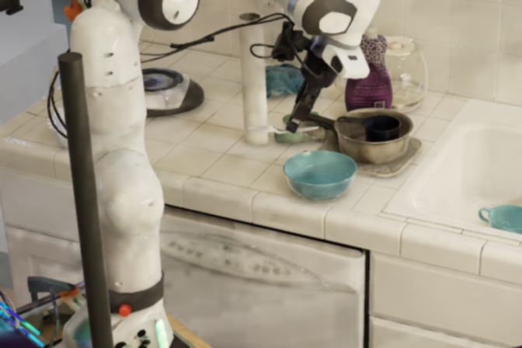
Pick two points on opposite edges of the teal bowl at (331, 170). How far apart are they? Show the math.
Real span ~ 13.3 cm
Edges: (285, 175), (354, 175)
Span in pixels = 354 - 285 = 69 px
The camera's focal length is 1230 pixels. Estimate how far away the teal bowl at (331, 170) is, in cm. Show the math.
Depth = focal length * real span / span in pixels = 1230 * 13.3 / 69 = 237.1 cm
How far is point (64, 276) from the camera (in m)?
2.773
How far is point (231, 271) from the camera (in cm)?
253.3
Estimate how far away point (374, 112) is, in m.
2.627
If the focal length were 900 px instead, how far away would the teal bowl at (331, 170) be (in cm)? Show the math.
Depth = focal length * real span / span in pixels = 900 * 13.3 / 69 = 173.5 cm
